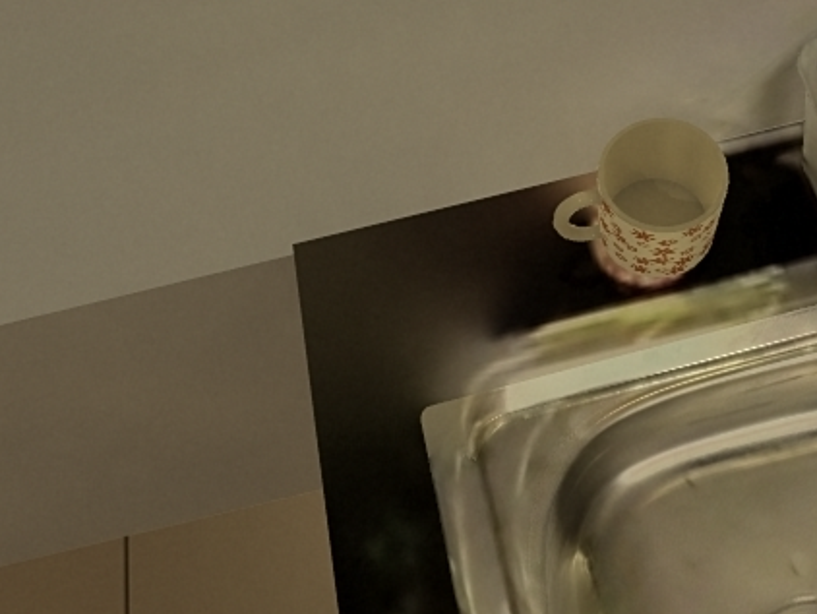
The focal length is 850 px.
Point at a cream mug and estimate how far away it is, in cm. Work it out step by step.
Position in the image: (659, 167)
Opposite edges: (615, 262), (687, 122)
Span in the image = √((687 - 615)² + (262 - 122)²) = 157 px
Actual span ≈ 10.6 cm
Depth = focal length × actual span / span in the image = 850 × 10.6 / 157 = 57.4 cm
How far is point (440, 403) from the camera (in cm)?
55.7
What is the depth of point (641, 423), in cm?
58.7
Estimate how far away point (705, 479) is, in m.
0.690
